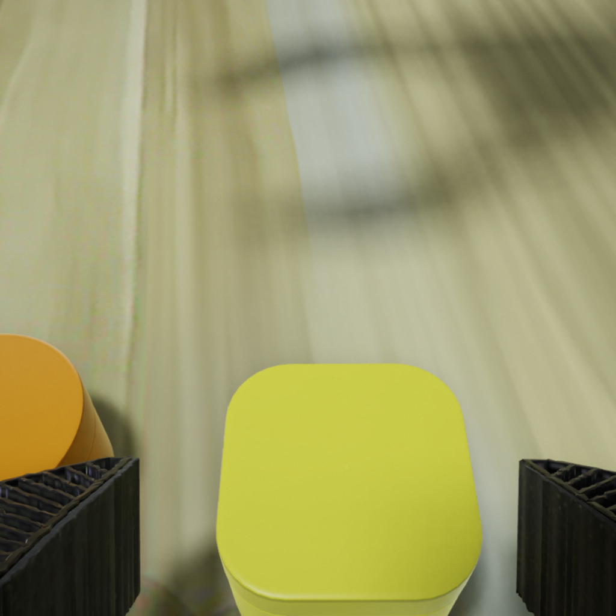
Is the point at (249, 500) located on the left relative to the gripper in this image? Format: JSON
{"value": true}

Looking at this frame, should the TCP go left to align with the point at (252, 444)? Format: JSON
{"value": true}

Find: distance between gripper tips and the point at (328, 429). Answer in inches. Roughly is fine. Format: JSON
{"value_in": 1}

